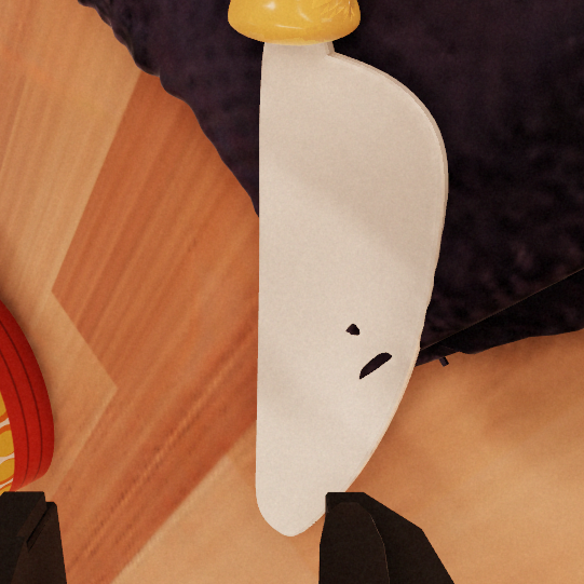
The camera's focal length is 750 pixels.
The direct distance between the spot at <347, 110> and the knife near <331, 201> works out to 0.4 in.
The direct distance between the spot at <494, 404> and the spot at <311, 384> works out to 1.0 in.
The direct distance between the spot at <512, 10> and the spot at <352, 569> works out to 2.2 in.
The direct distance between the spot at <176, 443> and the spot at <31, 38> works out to 3.6 in.
